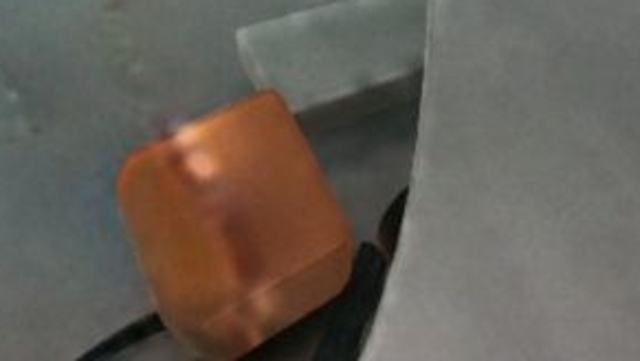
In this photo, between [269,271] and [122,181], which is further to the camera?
[122,181]

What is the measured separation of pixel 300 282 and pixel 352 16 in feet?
0.58

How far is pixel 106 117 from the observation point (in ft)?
1.18

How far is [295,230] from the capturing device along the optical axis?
25.1 cm

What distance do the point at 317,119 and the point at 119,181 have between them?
0.11 meters

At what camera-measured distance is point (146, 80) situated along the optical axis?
0.37 metres

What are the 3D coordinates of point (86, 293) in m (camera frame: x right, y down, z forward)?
(-0.107, 0.056, 0.305)

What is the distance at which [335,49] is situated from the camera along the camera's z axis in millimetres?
341

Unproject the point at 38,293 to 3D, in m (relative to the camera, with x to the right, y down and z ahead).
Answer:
(-0.129, 0.055, 0.307)

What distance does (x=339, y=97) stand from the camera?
327 mm

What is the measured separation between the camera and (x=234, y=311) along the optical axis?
0.24 m

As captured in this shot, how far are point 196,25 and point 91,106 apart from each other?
0.08 metres

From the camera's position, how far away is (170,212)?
258 millimetres

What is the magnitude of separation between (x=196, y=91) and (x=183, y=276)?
0.505 feet

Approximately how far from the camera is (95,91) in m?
0.37
